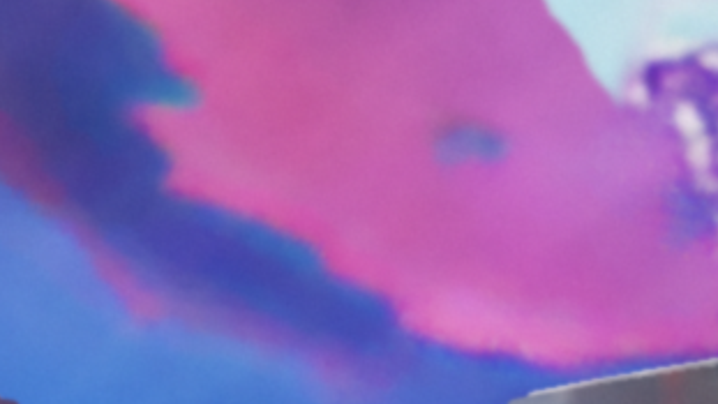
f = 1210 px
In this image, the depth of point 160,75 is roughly 20.7 cm.
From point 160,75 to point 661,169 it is 8.7 cm.
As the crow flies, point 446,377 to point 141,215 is 5.7 cm.
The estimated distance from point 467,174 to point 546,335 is 3.0 cm.
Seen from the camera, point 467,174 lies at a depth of 20.4 cm.
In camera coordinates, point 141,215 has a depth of 20.0 cm.
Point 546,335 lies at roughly 19.7 cm from the camera.
